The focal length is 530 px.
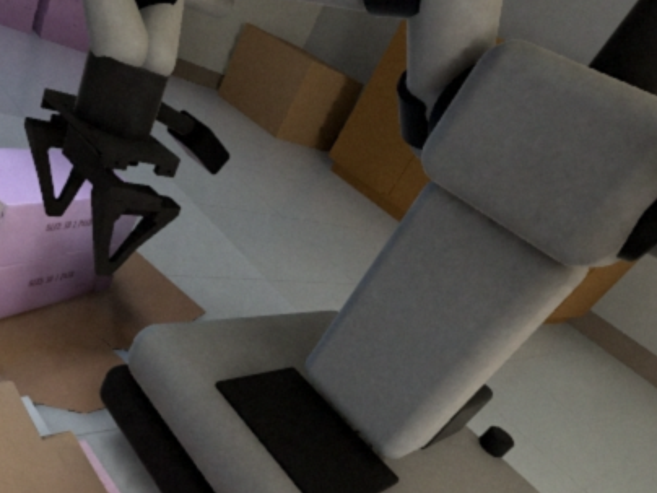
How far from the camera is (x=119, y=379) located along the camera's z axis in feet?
2.08

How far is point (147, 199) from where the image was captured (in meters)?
0.36

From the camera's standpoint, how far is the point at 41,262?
77.2 cm

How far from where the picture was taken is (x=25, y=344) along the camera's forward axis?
28.48 inches

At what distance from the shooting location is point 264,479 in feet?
1.68

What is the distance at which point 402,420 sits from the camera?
1.963ft

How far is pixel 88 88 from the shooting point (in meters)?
0.35

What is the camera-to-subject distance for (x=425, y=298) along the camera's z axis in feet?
1.96

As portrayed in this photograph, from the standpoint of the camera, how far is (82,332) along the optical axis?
2.694ft
